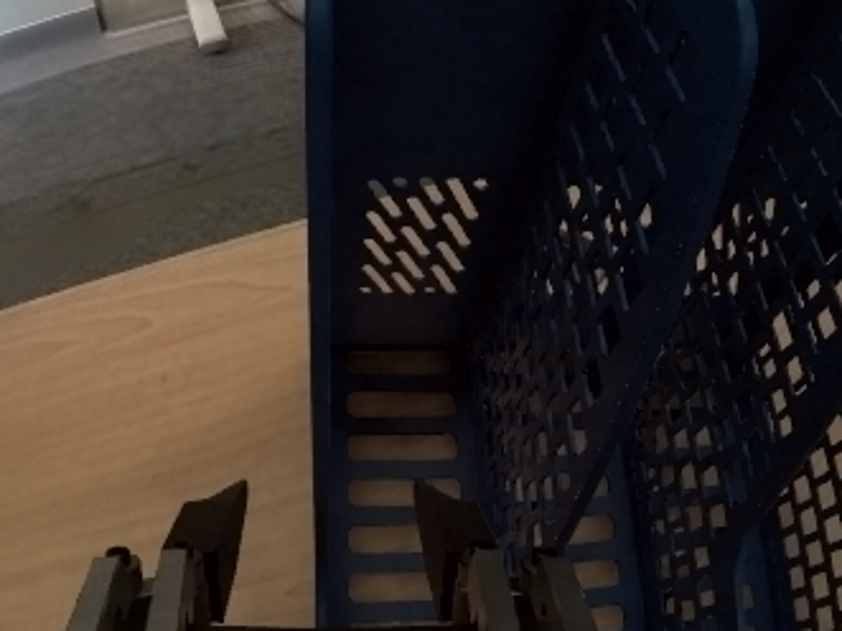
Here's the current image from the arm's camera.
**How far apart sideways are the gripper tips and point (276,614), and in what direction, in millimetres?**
Left: 26 millimetres

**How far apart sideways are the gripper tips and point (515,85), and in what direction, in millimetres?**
Right: 62 millimetres

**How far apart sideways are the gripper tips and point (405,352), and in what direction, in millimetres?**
Right: 42 millimetres

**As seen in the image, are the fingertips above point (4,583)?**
Yes

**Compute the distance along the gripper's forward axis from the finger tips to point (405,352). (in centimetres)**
16.7 centimetres

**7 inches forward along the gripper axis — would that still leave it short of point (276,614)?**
No

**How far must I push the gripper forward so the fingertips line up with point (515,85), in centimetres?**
2.9 centimetres

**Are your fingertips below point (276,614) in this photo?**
No

